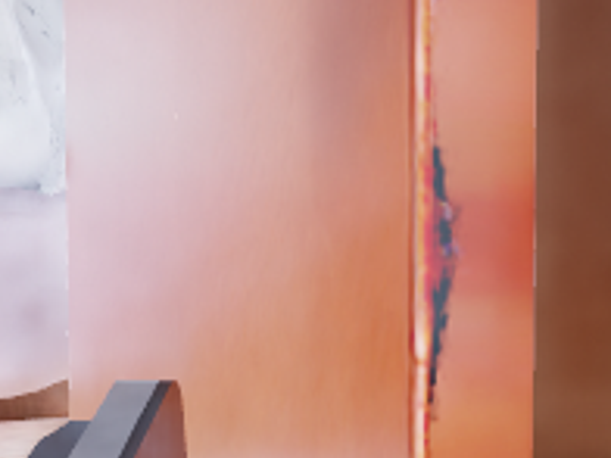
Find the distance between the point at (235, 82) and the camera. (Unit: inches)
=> Approximately 7.6 in.
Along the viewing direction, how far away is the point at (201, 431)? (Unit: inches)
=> Approximately 8.2 in.
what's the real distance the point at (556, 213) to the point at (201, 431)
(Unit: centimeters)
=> Approximately 10.4 cm.
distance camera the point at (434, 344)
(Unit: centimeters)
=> Approximately 14.7 cm.
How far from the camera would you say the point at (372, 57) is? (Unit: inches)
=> Approximately 6.1 in.
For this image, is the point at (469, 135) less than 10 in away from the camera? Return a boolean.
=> True
